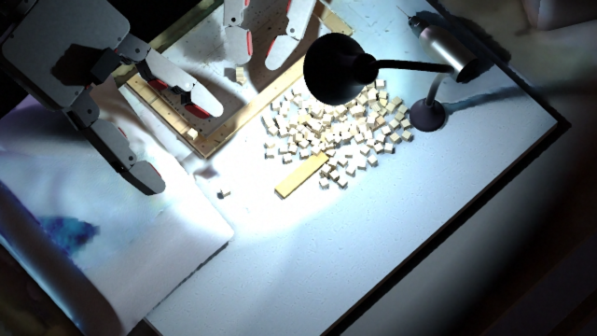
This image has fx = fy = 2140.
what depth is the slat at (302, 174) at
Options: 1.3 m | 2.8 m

2.8 m

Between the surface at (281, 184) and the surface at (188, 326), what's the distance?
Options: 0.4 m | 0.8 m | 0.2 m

0.2 m

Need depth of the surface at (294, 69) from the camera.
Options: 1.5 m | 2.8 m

2.8 m

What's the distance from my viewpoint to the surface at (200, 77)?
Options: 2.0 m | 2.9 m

2.9 m

